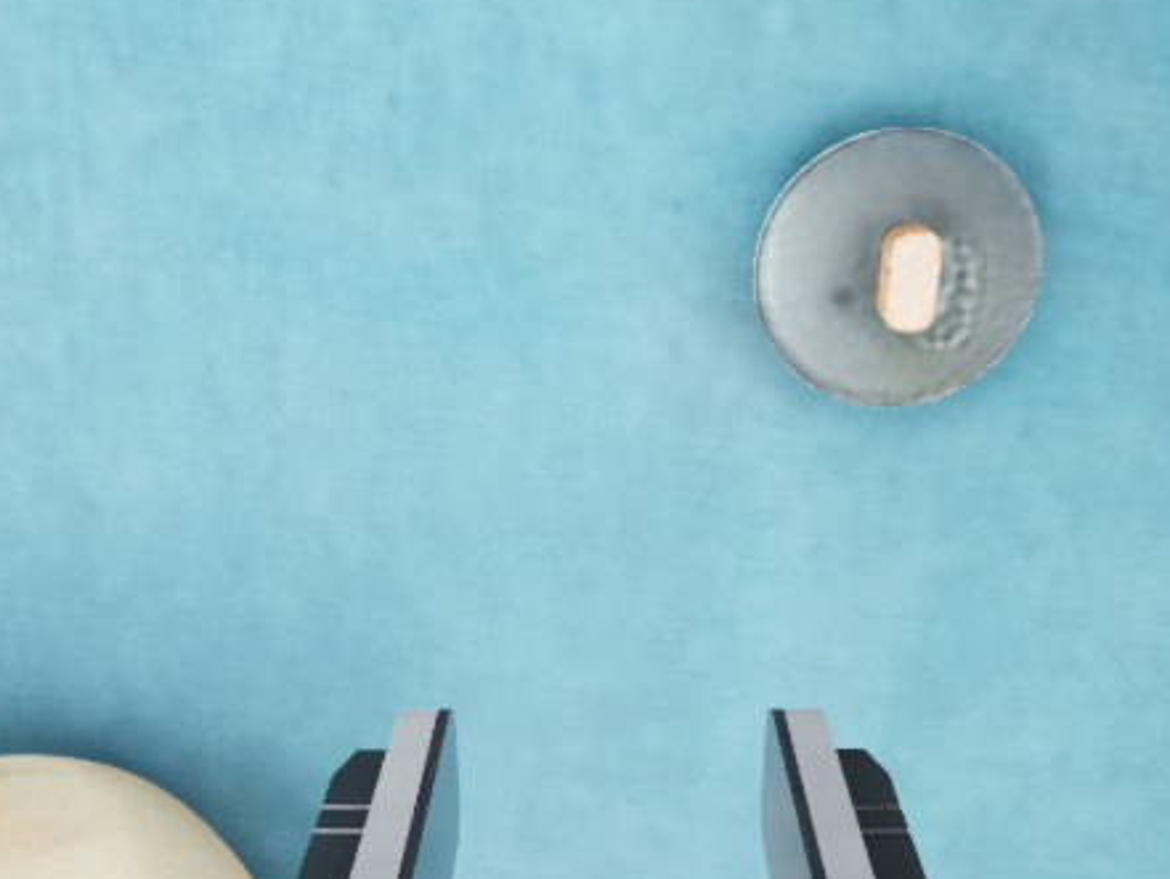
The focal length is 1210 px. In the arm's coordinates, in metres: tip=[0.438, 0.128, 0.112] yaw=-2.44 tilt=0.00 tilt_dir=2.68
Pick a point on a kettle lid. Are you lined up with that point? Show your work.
Kettle lid: pixel (921, 274)
Where the gripper would land: (607, 390)
Error right in the picture ≈ 0.065 m
Error up in the picture ≈ 0.035 m
Picture right, in the arm's axes = (cos(yaw), sin(yaw)) = (cos(-2.44), sin(-2.44)) = (-0.764, -0.645)
Picture up, in the arm's axes = (-sin(yaw), cos(yaw)) = (0.645, -0.764)
Move = error right × picture right + error up × picture up = 0.065 × (-0.764, -0.645) + 0.035 × (0.645, -0.764) = (-0.027, -0.069) m
Goal = tip + move = (0.438, 0.128) + (-0.027, -0.069) = (0.411, 0.059) m
Distance to move = √((-0.027)² + (-0.069)²) = 0.074 m
Lined up (within 0.02 m)? 0.074 ≥ 0.02, so no
